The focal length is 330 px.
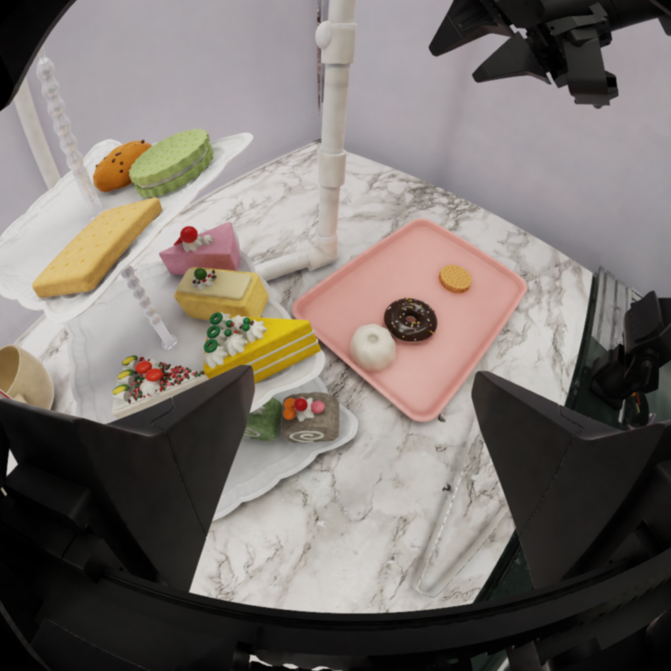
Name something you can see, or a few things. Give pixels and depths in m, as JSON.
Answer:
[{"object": "yellow cake slice", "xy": [234, 336], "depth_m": 0.194}, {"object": "chocolate donut", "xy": [422, 312], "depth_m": 0.407}, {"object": "round golden-tan baked treat", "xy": [454, 273], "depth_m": 0.464}, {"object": "yellow rectangular biscuit", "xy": [96, 240], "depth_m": 0.103}]

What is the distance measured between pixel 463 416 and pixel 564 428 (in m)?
0.32

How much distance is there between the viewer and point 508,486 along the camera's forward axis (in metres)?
0.08

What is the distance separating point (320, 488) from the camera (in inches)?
12.08

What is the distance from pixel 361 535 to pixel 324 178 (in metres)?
0.39

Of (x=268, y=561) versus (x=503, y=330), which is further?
(x=503, y=330)

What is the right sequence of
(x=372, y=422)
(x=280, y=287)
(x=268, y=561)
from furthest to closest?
(x=280, y=287)
(x=372, y=422)
(x=268, y=561)

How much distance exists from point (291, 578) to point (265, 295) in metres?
0.26

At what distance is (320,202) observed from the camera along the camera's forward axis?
0.40m

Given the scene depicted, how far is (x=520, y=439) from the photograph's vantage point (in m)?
0.08

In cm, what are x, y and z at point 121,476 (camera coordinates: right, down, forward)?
(-3.7, 2.4, 4.5)

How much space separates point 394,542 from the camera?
0.904ft

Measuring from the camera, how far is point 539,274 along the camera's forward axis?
0.49 m

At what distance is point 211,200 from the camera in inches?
23.07

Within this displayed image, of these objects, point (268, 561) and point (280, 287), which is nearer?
point (268, 561)

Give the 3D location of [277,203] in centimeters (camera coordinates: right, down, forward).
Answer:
(-10.9, -24.4, 57.6)

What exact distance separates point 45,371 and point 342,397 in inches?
15.29

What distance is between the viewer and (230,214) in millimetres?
557
